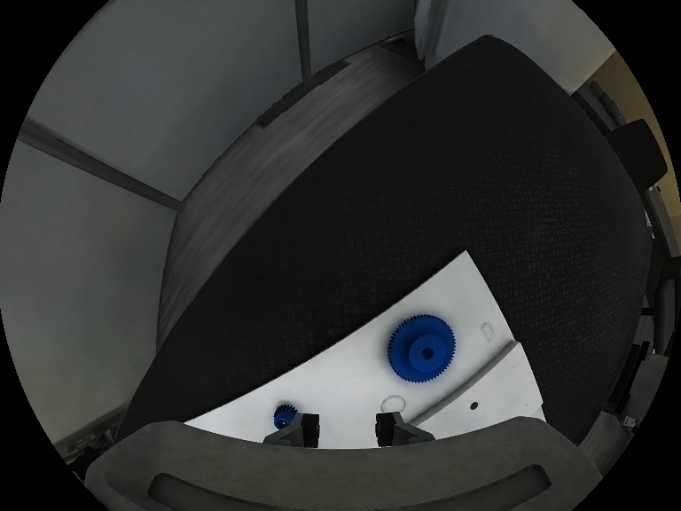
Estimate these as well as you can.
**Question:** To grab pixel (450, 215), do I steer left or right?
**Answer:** Looks like right.

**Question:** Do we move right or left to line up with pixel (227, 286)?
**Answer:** My answer: left.

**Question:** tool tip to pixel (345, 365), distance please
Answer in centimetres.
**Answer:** Estimated at 6.8 cm.

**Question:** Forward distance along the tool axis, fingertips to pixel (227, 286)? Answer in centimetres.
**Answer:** Approximately 7.7 cm.

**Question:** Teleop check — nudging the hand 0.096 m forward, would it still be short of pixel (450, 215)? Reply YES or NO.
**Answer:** NO

